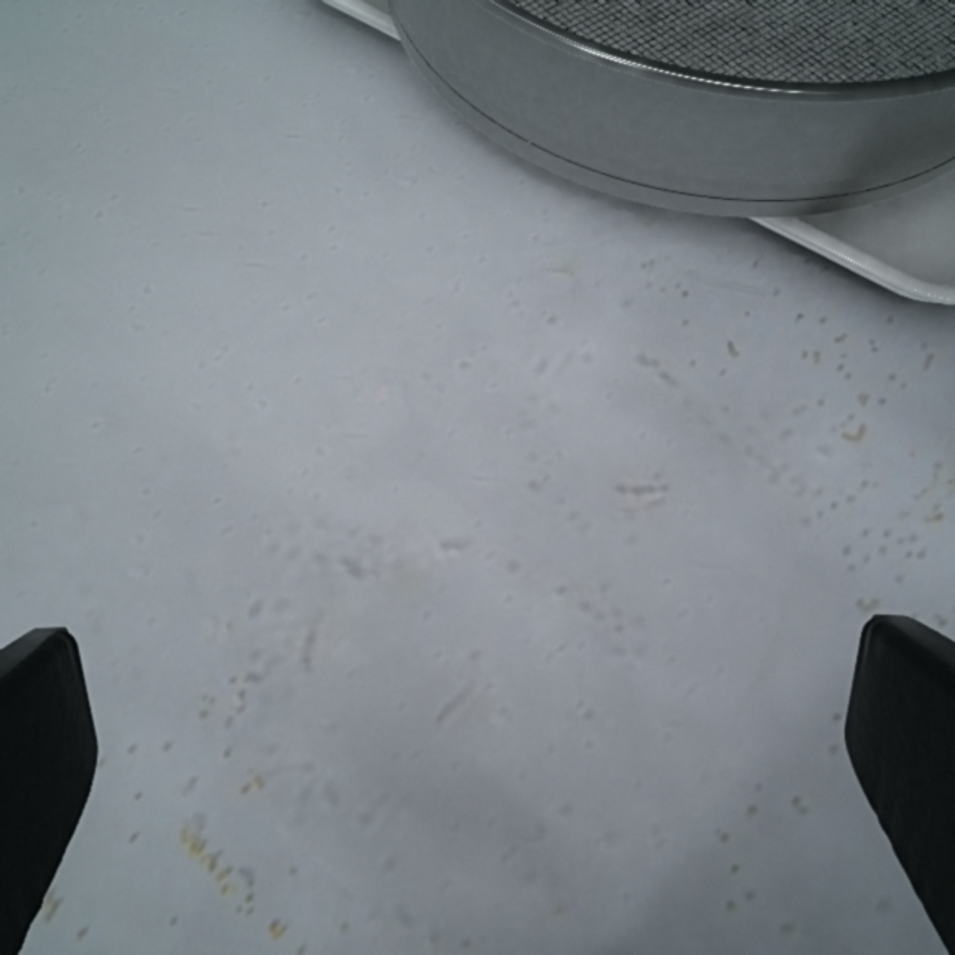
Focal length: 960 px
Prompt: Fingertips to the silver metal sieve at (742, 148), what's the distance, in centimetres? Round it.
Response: Around 16 centimetres, I'd say.

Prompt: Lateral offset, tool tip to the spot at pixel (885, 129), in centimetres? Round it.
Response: It comes to 10 centimetres right.

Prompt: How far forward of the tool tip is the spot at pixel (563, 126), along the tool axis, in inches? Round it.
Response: 6 inches along the approach axis.

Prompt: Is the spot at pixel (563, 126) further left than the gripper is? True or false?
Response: false

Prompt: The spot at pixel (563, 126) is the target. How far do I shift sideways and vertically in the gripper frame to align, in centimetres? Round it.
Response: Move 2 centimetres right and 6 centimetres up.

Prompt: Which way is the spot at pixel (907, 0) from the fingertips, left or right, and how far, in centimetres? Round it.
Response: It comes to 14 centimetres right.

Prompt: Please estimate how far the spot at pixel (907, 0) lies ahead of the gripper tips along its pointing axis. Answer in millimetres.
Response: That'd be 232 millimetres.

